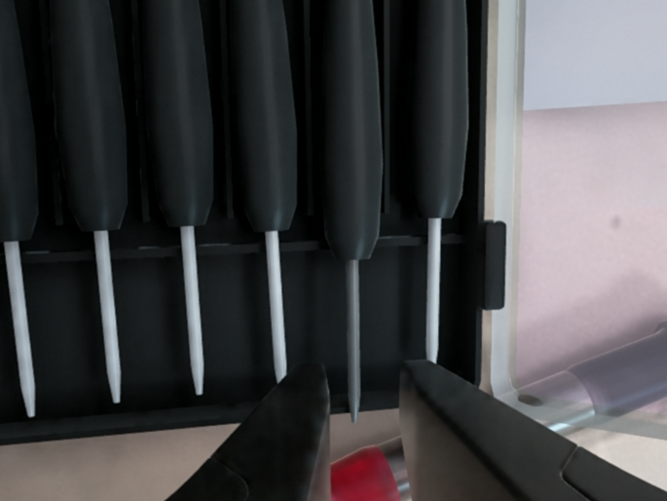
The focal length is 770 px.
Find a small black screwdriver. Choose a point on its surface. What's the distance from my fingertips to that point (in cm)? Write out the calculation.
Where the fingertips would meet: pixel (361, 396), depth: about 11.2 cm
Small black screwdriver: pixel (358, 98), depth: about 12.5 cm
Forward = object depth - fingertip depth = 12.5 - 11.2 = 1.3 cm
Right of the fingertips: about 0.1 cm
Down from the fingertips: about -4.7 cm
Total distance = sqrt(forward^2 + right^2 + down^2) = sqrt(1.3^2 + 0.1^2 + (-4.7)^2) = 4.9 cm
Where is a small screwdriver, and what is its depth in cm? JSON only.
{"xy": [255, 158], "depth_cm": 12.5}
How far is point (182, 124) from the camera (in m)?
0.120
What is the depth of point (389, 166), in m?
0.140
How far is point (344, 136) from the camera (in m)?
0.125
